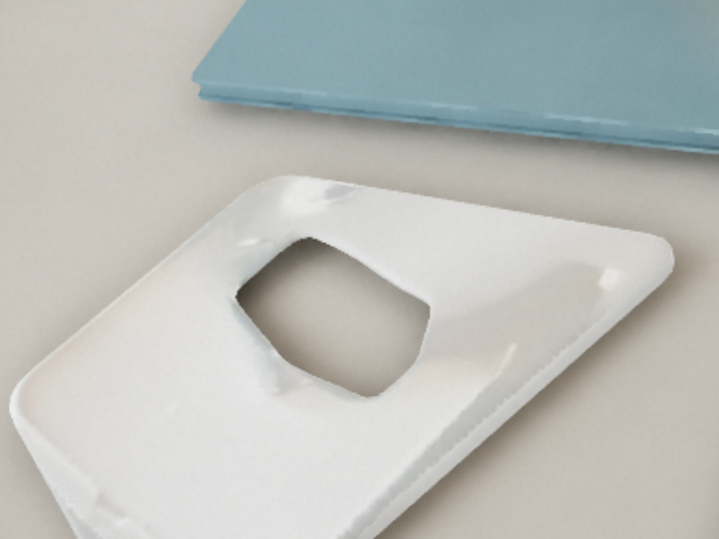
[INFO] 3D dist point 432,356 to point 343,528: 3.7 centimeters.
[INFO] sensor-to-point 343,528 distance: 23.7 centimeters.
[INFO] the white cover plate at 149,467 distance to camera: 25.7 centimeters.
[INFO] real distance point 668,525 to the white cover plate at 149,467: 8.9 centimeters.
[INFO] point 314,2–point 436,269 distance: 9.1 centimeters.
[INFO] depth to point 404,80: 30.9 centimeters.
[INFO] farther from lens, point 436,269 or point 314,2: Point 314,2.
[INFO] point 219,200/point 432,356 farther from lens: Point 219,200.
